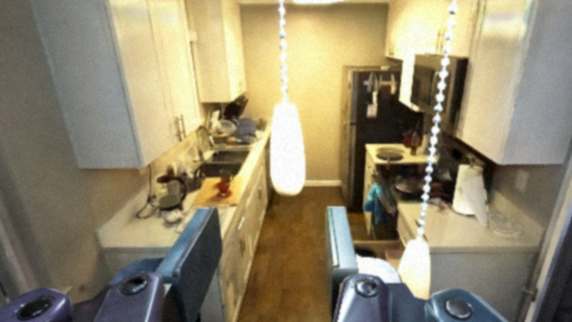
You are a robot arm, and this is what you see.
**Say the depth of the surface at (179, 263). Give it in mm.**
84 millimetres

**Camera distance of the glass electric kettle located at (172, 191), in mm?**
1977 millimetres

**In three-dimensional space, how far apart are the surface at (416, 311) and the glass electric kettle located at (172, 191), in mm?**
2050 millimetres

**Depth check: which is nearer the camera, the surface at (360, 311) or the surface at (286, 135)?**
the surface at (360, 311)

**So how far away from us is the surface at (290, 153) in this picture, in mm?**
131 millimetres

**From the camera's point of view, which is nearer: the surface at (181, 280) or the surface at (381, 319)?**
the surface at (381, 319)

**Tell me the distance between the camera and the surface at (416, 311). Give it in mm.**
69 millimetres

